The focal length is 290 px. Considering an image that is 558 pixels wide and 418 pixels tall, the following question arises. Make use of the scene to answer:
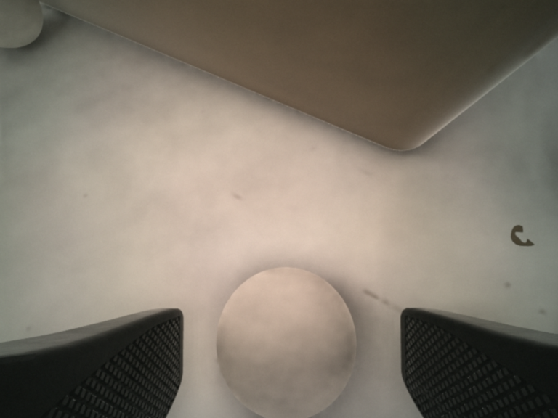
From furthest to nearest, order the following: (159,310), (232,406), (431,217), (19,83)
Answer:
(19,83) → (431,217) → (232,406) → (159,310)

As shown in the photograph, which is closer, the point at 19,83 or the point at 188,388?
the point at 188,388

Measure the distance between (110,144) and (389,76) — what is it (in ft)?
0.41

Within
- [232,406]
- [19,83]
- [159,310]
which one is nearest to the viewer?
[159,310]

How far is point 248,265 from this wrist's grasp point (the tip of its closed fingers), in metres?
0.04

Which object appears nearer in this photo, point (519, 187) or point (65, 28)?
point (519, 187)

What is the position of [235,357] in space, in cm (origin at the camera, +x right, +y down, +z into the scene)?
(-1.0, 3.6, 7.0)

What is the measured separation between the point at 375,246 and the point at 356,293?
0.070 feet

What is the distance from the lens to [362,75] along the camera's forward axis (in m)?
0.10

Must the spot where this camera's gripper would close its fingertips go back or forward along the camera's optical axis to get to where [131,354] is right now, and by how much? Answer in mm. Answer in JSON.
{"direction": "back", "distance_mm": 27}

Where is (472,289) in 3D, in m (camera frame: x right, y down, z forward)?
(0.075, 0.031, 0.111)

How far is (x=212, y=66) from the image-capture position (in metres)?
0.14

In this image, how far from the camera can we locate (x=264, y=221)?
4.82 inches

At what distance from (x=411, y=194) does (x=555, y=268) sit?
2.39 inches

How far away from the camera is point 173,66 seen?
0.523ft

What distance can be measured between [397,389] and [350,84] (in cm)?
10.8

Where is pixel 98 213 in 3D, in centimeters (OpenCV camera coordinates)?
(-7.8, 0.2, 12.4)

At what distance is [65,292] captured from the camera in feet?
0.36

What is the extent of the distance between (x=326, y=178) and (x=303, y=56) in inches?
2.00

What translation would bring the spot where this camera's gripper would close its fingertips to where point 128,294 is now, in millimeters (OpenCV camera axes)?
(-62, -5, 27)

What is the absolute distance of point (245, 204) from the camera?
0.13m

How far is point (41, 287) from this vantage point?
111 millimetres

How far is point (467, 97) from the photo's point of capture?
0.297 ft

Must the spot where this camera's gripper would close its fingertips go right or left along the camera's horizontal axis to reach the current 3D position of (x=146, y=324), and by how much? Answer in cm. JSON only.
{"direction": "left", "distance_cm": 3.2}

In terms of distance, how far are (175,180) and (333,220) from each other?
73mm

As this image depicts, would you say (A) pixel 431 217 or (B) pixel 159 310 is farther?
(A) pixel 431 217

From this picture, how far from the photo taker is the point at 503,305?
0.11m
